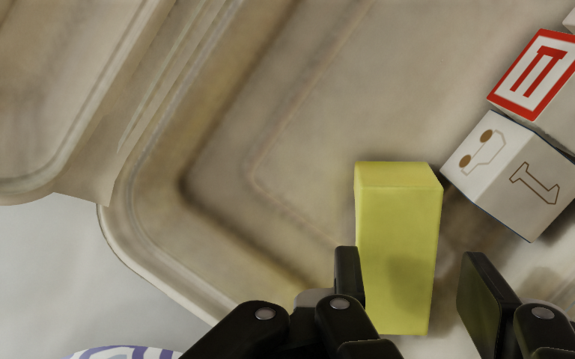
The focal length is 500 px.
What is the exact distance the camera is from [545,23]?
17.8 centimetres

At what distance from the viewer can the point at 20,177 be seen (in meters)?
0.163

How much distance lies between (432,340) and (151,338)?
0.125m

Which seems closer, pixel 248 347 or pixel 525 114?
pixel 248 347

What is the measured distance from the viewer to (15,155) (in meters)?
0.165

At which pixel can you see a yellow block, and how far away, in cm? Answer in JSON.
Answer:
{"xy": [384, 214], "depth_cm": 17.1}

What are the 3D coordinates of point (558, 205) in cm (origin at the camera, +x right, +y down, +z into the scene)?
(9.1, 0.9, 16.9)

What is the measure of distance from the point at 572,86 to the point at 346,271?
0.294 feet

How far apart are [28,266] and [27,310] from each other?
0.073 ft

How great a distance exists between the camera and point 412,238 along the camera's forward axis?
0.569 feet

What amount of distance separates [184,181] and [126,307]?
0.068 metres

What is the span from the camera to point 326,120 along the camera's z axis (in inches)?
7.52

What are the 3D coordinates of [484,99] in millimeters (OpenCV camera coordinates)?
(73, -30, 186)

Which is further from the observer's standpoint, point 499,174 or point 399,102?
point 399,102

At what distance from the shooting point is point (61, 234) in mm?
218

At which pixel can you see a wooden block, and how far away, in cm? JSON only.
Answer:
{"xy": [513, 154], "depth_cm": 16.1}

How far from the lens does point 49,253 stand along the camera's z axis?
0.221 metres

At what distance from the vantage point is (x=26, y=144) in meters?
0.166
